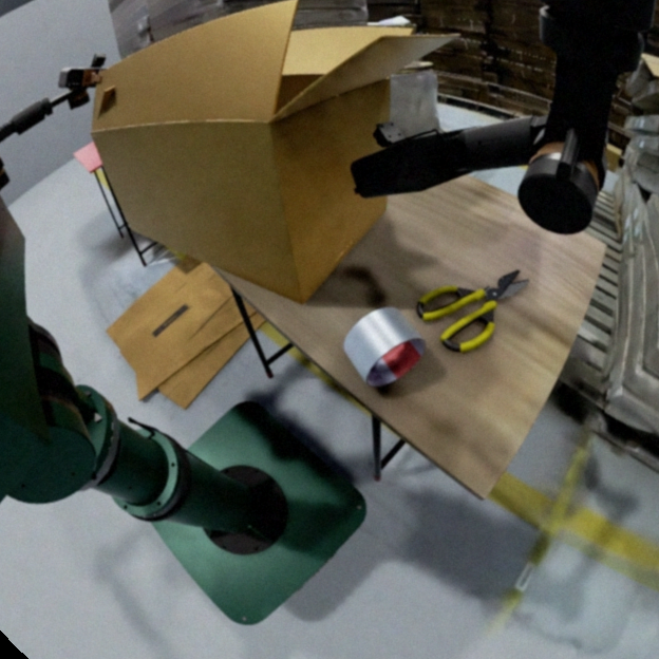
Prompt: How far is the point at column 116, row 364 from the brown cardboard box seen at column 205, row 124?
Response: 58.2 inches

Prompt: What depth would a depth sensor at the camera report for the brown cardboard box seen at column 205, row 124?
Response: 11.7 inches

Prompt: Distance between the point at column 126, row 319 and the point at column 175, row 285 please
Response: 13.4 inches

